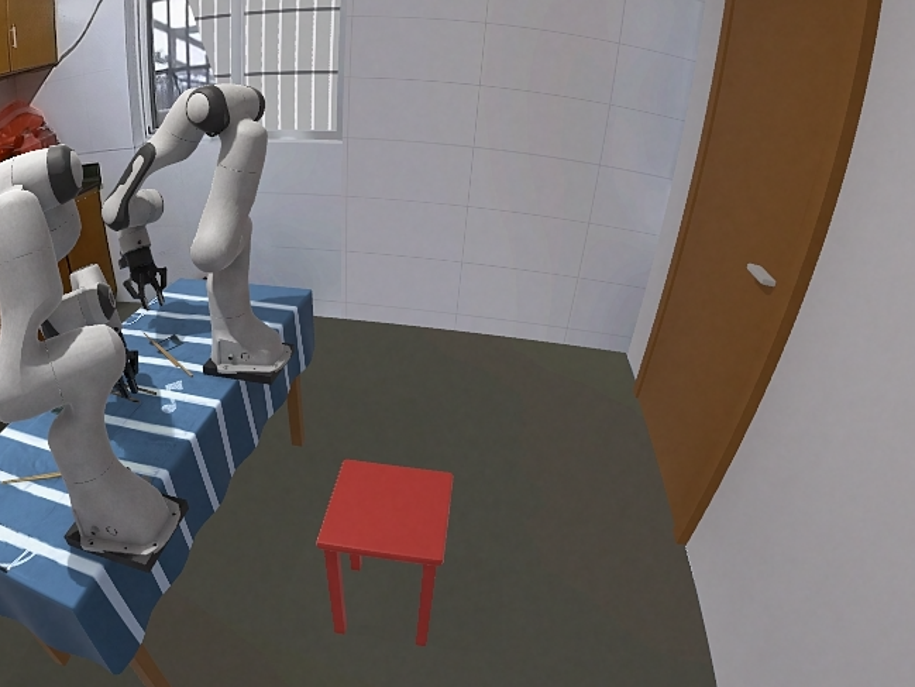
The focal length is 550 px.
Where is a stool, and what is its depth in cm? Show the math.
Position in the image: (406, 508)
Endpoints: (317, 543), (444, 560)
Apparent size = √((444 - 317)² + (560 - 543)²) = 128 px
True size ≈ 29.6 cm
Distance = focal length · true size / apparent size = 550 · 29.6 / 128 = 127.2 cm
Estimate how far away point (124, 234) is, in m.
1.30
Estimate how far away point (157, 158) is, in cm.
112.4
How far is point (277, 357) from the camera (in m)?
1.41
